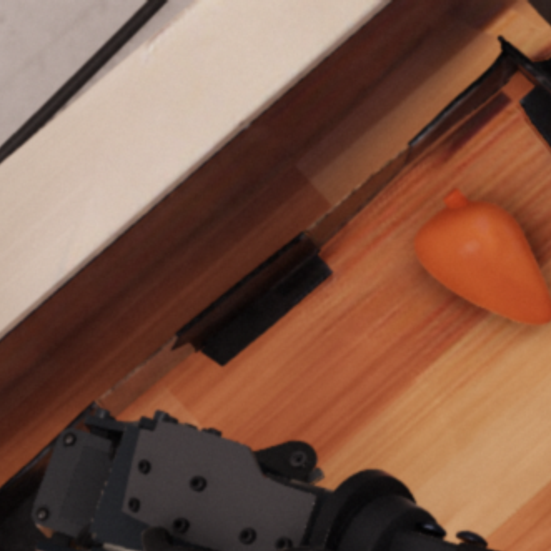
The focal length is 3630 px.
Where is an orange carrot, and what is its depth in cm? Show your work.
Pixel: (456, 250)
Opposite edges: (466, 298), (520, 229)
Span in the image = sqrt((520 - 466)^2 + (298 - 229)^2) = 88 px
Physical span ≈ 3.0 cm
Distance from the camera = focal length * physical span / span in the image = 3630 * 3.0 / 88 = 123.8 cm
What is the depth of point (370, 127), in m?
1.292
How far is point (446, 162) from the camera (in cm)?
128.7
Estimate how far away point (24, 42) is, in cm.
186.8
